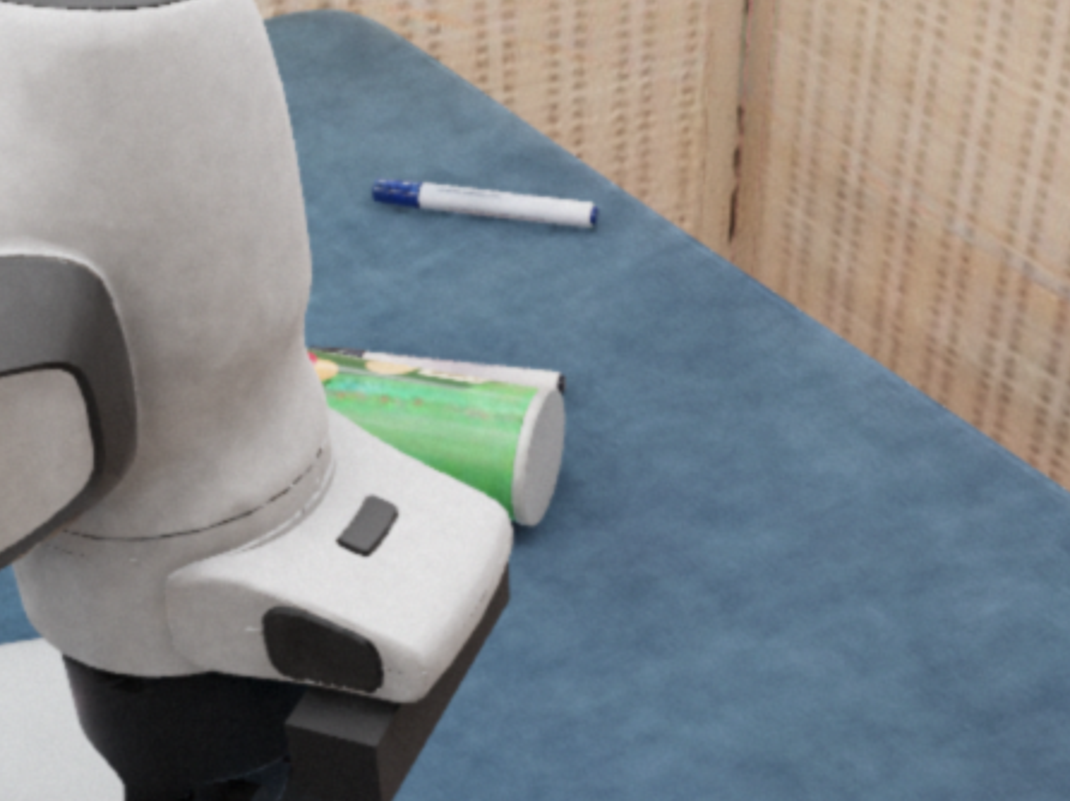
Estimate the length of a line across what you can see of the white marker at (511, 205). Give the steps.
Actual span ≈ 11.2 cm
Endpoints: (420, 195), (597, 216)
Span in the image = √((597 − 420)² + (216 − 195)²) = 178 px
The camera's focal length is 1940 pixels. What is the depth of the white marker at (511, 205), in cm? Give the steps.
Distance = focal length × actual span / span in the image = 1940 × 11.2 / 178 = 122.1 cm
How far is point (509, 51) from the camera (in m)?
1.560
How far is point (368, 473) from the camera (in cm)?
50.8
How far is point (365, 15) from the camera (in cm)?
148.7
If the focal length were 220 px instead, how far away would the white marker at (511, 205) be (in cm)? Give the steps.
Distance = focal length × actual span / span in the image = 220 × 11.2 / 178 = 13.8 cm
